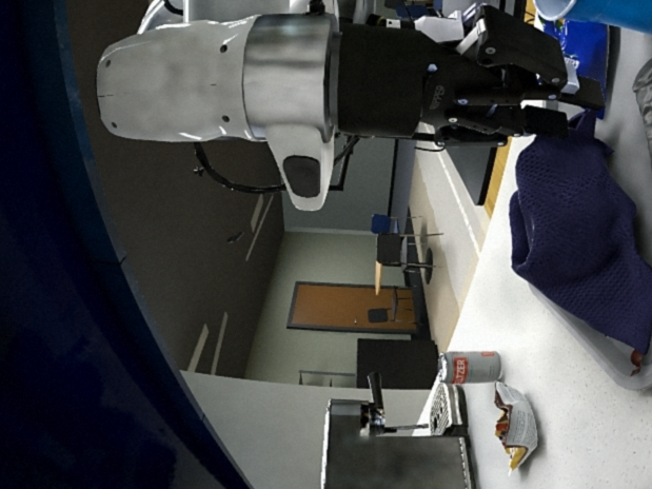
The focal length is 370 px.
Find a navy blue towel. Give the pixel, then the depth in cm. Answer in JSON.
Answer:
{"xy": [572, 178], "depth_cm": 28.1}

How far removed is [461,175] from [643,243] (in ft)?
2.153

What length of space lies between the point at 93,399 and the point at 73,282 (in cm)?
17.3

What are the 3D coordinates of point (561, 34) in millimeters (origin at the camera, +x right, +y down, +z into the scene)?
(248, -227, 289)

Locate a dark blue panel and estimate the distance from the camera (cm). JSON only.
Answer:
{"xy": [218, 450], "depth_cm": 81.1}

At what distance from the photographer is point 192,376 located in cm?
175.9

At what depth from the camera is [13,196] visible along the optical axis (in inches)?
11.46

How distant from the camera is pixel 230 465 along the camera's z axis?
884 millimetres

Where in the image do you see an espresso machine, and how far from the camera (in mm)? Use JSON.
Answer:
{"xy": [399, 469], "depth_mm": 592}

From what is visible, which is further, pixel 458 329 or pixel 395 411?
pixel 395 411

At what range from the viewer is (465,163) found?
844mm

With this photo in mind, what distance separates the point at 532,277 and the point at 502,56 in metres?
0.254

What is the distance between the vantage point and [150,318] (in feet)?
1.677

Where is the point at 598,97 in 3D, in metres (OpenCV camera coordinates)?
(0.175, -0.096, 0.177)

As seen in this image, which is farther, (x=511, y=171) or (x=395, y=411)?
(x=395, y=411)

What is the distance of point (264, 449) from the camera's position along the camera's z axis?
1.458 metres

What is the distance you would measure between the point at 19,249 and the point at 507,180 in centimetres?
71.7

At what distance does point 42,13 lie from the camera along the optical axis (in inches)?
9.44

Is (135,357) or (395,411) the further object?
(395,411)

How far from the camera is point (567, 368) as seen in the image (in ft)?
1.165
